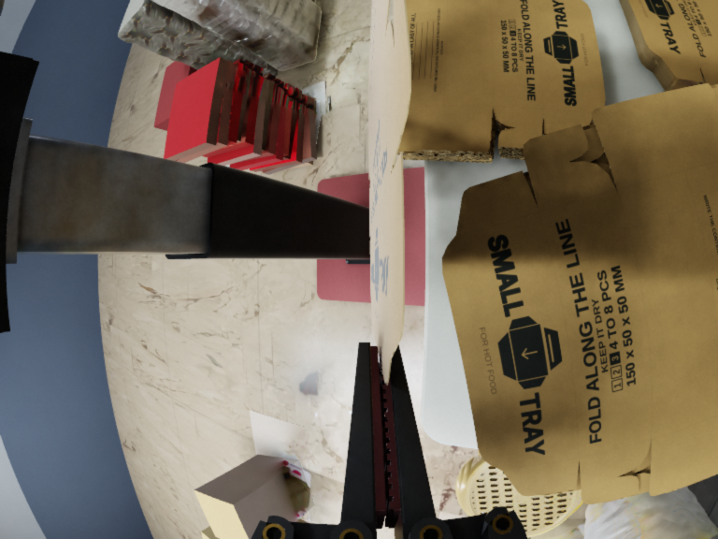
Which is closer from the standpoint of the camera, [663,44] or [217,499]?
[663,44]

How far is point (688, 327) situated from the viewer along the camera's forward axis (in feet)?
0.404

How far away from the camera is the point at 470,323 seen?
7.40 inches

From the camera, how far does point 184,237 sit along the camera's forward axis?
45.2cm

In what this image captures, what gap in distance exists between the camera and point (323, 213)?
2.514ft

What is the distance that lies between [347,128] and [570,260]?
123.8 centimetres

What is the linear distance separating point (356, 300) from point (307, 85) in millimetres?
984

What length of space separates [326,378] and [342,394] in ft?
0.308

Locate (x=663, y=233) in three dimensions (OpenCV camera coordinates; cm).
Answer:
(17.1, -2.0, 13.2)

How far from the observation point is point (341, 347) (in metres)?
1.284

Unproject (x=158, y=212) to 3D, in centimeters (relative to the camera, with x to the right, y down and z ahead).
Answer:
(-28.3, -8.0, 40.8)

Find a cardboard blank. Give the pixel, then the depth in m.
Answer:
(399, 63), 0.062 m

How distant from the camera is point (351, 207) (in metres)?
0.888

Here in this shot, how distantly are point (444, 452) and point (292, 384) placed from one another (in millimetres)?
716

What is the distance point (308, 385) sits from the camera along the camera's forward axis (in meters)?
1.366

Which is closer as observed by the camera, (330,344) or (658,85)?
(658,85)

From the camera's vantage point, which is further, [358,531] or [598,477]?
[598,477]

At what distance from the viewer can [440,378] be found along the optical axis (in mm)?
354
